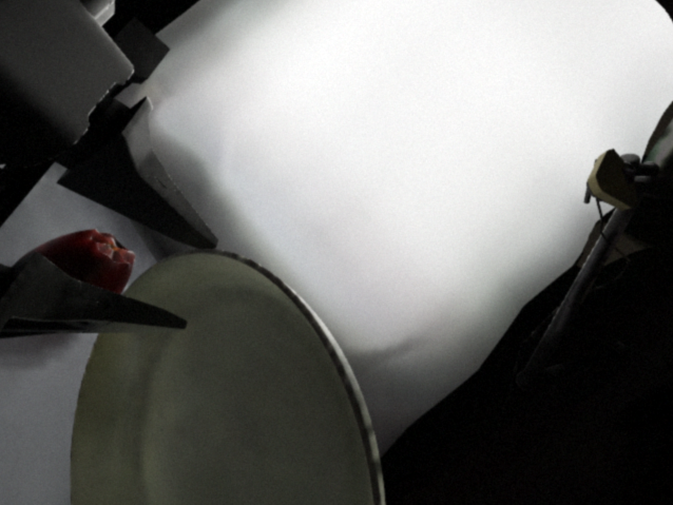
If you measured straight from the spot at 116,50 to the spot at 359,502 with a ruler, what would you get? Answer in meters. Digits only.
0.180

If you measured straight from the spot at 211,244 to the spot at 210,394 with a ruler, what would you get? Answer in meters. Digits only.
0.078

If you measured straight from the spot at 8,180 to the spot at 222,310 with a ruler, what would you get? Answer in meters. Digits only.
0.102

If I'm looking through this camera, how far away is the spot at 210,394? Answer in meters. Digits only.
0.218

